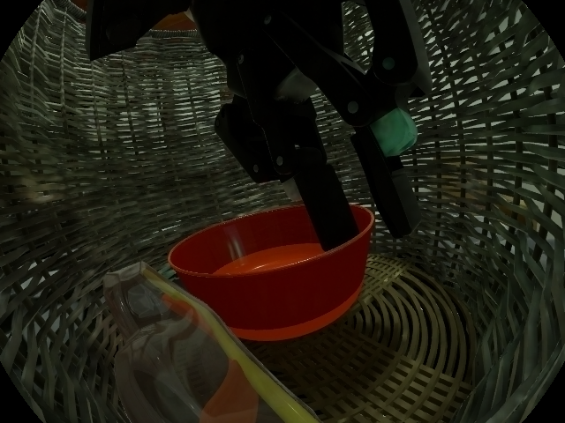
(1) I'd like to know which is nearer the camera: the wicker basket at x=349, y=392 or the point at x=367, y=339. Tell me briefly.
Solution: Looks like the wicker basket at x=349, y=392.
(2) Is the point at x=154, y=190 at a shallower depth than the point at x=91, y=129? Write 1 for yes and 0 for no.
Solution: 0
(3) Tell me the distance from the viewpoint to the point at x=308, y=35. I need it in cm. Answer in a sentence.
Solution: It's roughly 6.2 centimetres from the lens.
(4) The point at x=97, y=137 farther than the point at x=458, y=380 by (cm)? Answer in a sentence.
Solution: My estimate is 6.6 centimetres.
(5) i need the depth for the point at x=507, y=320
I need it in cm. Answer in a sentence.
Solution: I'd estimate 3.7 centimetres.
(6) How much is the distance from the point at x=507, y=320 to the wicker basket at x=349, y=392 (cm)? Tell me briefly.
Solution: Looks like 5.9 centimetres.
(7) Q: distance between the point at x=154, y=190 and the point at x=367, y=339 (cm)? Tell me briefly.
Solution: Close to 16.8 centimetres.
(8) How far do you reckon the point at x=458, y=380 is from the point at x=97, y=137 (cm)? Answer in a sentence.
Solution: The distance is about 22.7 centimetres.
